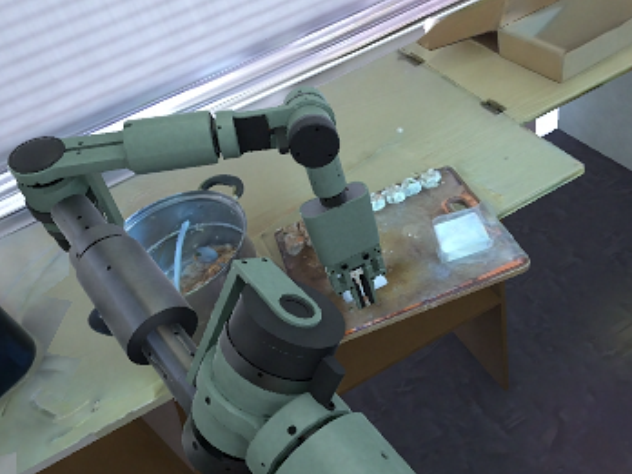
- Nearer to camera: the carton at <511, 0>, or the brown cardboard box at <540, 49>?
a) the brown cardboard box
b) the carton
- a
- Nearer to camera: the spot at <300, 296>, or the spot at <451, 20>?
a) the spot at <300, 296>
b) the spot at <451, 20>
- a
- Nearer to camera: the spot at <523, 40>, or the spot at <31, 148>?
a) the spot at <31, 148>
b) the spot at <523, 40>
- a
